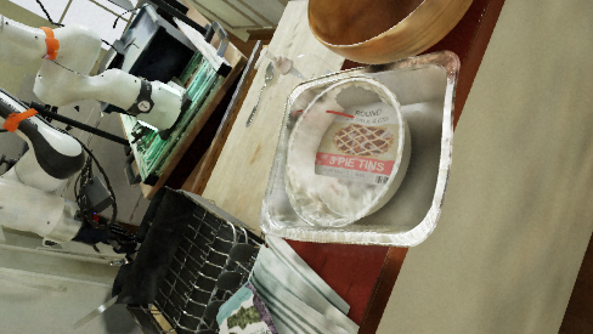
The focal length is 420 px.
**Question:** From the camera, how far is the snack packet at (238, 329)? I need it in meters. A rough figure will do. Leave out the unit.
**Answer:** 0.65

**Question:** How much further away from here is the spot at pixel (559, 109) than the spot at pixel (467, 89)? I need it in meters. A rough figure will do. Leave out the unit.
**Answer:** 0.35

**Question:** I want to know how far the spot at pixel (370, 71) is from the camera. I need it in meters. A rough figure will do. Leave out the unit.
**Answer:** 0.62

